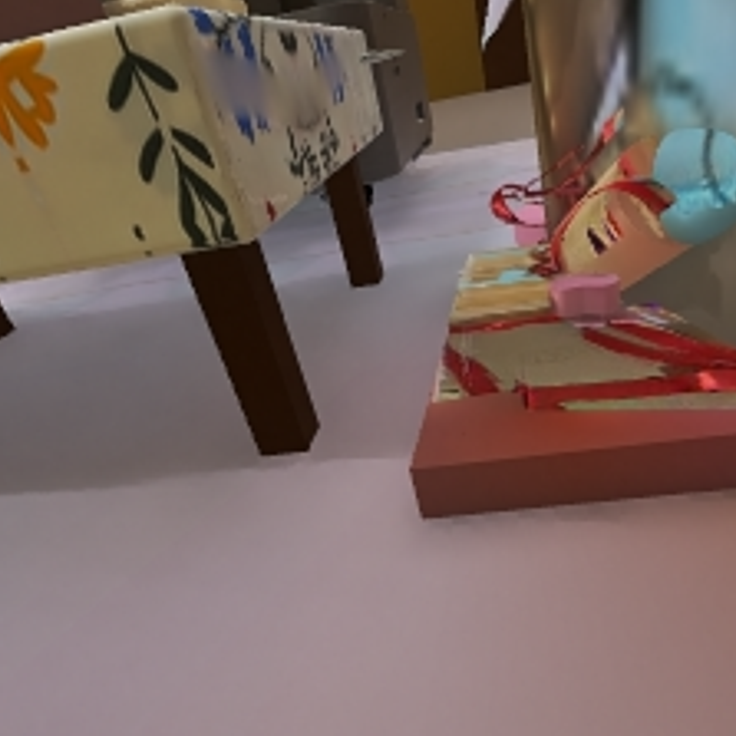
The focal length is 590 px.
depth at the craft board at 546,371 ... 309 mm
estimated depth of the spot at 678,328 ... 316 mm
3D dist the spot at 618,377 to the craft board at 546,371 ... 39 mm
viewer distance to the craft decoration at 612,219 ... 344 mm
distance camera to the spot at 463,292 ... 434 mm
